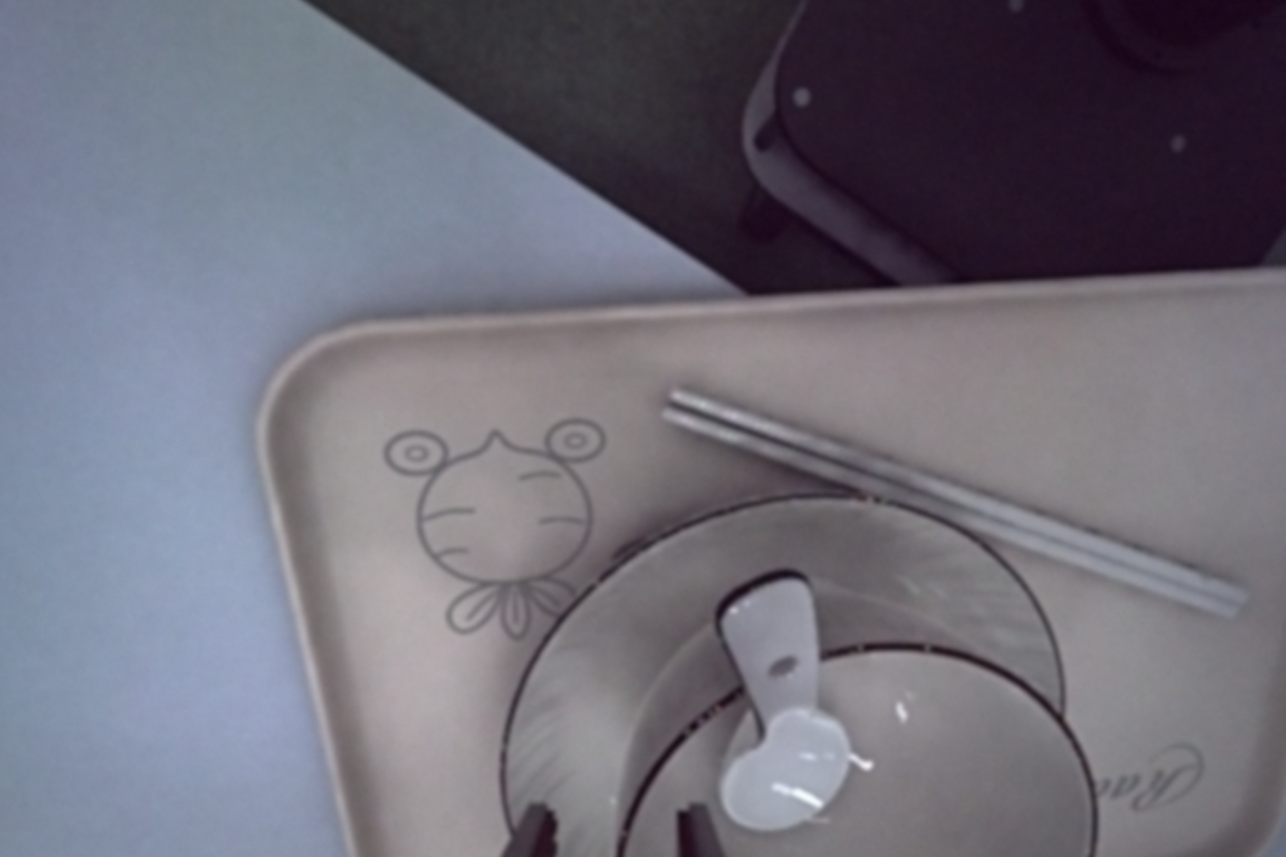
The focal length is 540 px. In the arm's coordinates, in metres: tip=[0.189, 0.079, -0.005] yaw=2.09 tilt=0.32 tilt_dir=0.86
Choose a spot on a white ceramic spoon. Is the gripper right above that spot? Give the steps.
White ceramic spoon: pixel (780, 721)
Spot straight below the gripper: (614, 817)
Error right in the picture ≈ 0.051 m
Error up in the picture ≈ 0.005 m
Picture right, in the arm's axes = (cos(yaw), sin(yaw)) = (cos(2.09), sin(2.09)) = (-0.496, 0.868)
Picture up, in the arm's axes = (-sin(yaw), cos(yaw)) = (-0.868, -0.496)
Move = error right × picture right + error up × picture up = 0.051 × (-0.496, 0.868) + 0.005 × (-0.868, -0.496) = (-0.030, 0.042) m
Target = tip + move = (0.189, 0.079) + (-0.030, 0.042) = (0.159, 0.121) m
Distance to move = √((-0.030)² + 0.042²) = 0.052 m
Lined up (within 0.02 m)? 0.052 ≥ 0.02, so no
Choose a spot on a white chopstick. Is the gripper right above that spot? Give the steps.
White chopstick: pixel (920, 501)
Spot straight below the gripper: (614, 817)
Error right in the picture ≈ 0.108 m
Error up in the picture ≈ 0.065 m
Picture right, in the arm's axes = (cos(yaw), sin(yaw)) = (cos(2.09), sin(2.09)) = (-0.496, 0.868)
Picture up, in the arm's axes = (-sin(yaw), cos(yaw)) = (-0.868, -0.496)
Move = error right × picture right + error up × picture up = 0.108 × (-0.496, 0.868) + 0.065 × (-0.868, -0.496) = (-0.110, 0.062) m
Target = tip + move = (0.189, 0.079) + (-0.110, 0.062) = (0.079, 0.141) m
Distance to move = √((-0.110)² + 0.062²) = 0.126 m
Lined up (within 0.02 m)? 0.126 ≥ 0.02, so no
